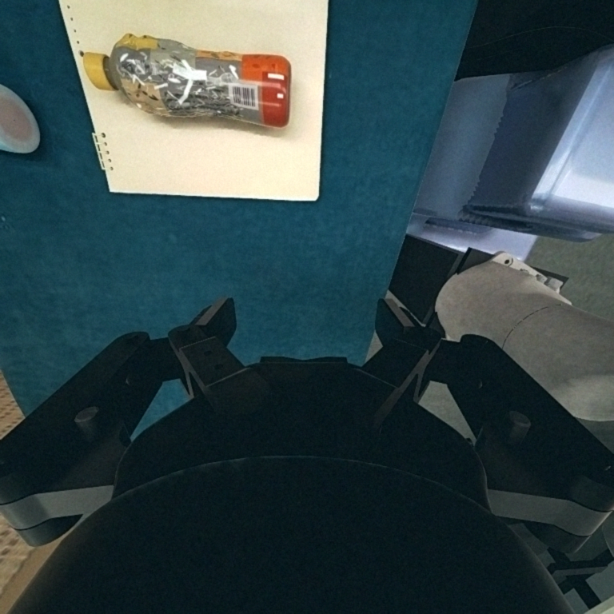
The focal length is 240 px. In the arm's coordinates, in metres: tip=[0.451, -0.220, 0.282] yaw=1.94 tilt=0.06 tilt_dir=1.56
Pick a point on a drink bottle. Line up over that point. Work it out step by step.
Drink bottle: at (237, 76)
Where the gripper would land: (298, 238)
Error right in the picture ~ -0.062 m
Error up in the picture ~ 0.175 m
Picture right, in the arm's axes = (cos(yaw), sin(yaw)) = (cos(1.94), sin(1.94)) = (-0.361, 0.933)
Picture up, in the arm's axes = (-sin(yaw), cos(yaw)) = (-0.933, -0.361)
Move = error right * picture right + error up * picture up = -0.062 * (-0.361, 0.933) + 0.175 * (-0.933, -0.361) = (-0.141, -0.121) m
Goal = tip + move = (0.451, -0.220) + (-0.141, -0.121) = (0.310, -0.341) m
Length of the move = sqrt((-0.141)**2 + (-0.121)**2) = 0.186 m
Lined up before the move (within 0.02 m)? 0.186 >= 0.02, so no
